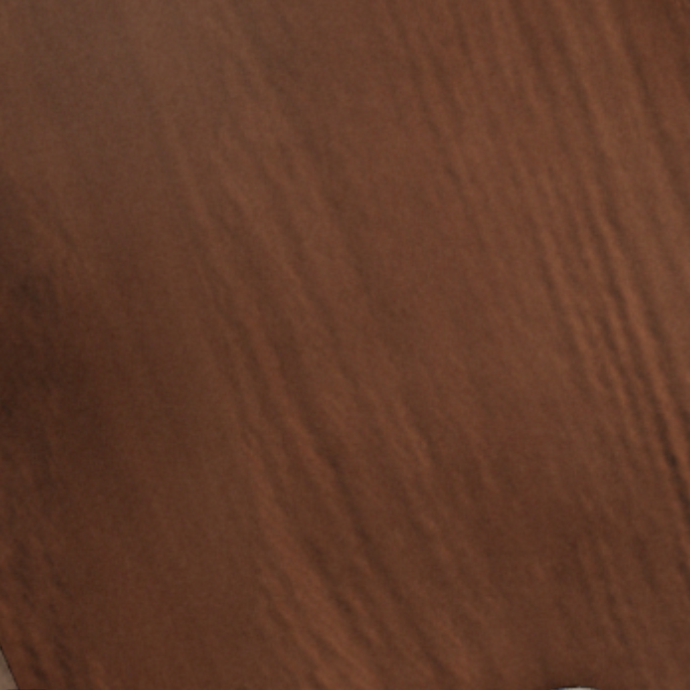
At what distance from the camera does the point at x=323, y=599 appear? Approx. 0.283 m
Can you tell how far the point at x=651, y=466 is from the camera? Approx. 0.271 m
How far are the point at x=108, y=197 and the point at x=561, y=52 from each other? Approx. 0.094 m
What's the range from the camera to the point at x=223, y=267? Approx. 0.262 m
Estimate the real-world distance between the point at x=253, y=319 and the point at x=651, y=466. Approx. 0.086 m
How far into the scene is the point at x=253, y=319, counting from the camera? Approx. 0.265 m
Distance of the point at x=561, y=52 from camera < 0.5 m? Yes
